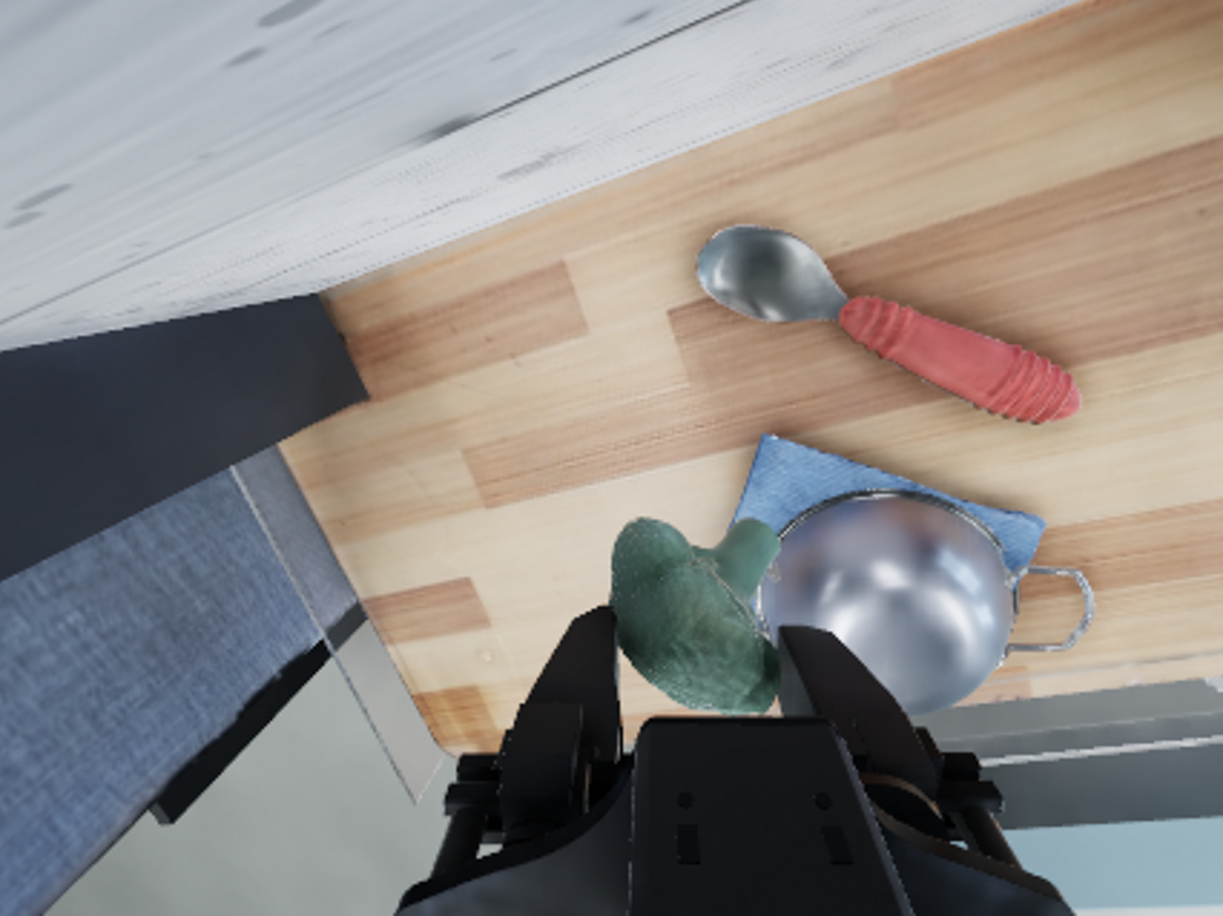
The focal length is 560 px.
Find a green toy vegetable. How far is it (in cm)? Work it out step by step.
Location: (722, 656)
Edges: (617, 615), (755, 615)
Size in pixels = 755 - 617 = 138 px
Real size: about 3.3 cm
Depth = focal length * real size / size in pixels = 560 * 3.3 / 138 = 13.4 cm
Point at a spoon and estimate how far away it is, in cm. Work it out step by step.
Location: (773, 282)
Edges: (701, 247), (1082, 401)
Size in pixels = sqrt((1082 - 701)^2 + (401 - 247)^2) = 411 px
Real size: about 13.4 cm
Depth = focal length * real size / size in pixels = 560 * 13.4 / 411 = 18.3 cm
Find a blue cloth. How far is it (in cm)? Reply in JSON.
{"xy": [779, 483], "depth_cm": 21.3}
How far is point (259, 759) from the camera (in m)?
1.182
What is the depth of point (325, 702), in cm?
109.0
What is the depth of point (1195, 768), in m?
0.433
